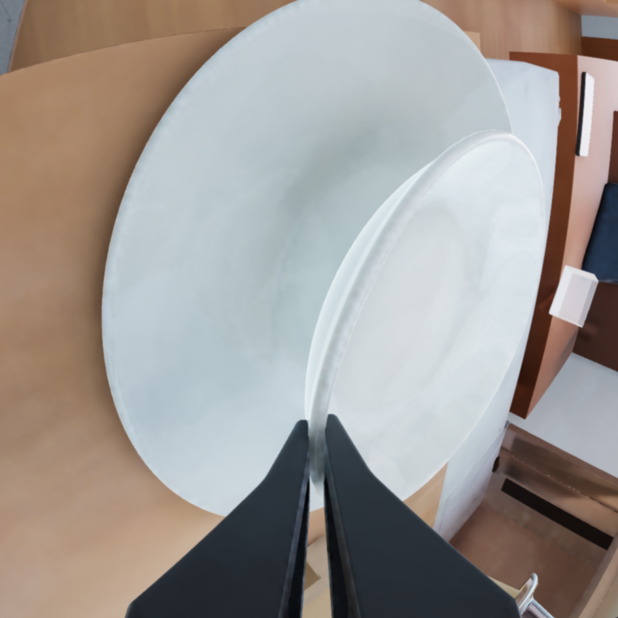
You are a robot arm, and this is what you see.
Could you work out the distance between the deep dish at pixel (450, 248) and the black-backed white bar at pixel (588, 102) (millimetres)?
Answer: It comes to 747 millimetres.
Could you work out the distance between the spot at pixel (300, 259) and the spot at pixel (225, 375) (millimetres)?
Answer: It comes to 55 millimetres.
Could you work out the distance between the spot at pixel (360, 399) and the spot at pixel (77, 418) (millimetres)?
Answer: It comes to 108 millimetres.
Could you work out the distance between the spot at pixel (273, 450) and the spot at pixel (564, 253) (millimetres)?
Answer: It comes to 813 millimetres.
